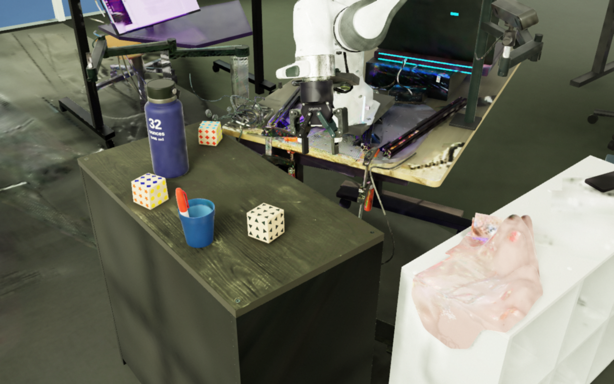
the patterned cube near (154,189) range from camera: 1.35 m.
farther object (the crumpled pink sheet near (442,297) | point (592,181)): Point (592,181).
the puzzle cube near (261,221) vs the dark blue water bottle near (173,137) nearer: The puzzle cube.
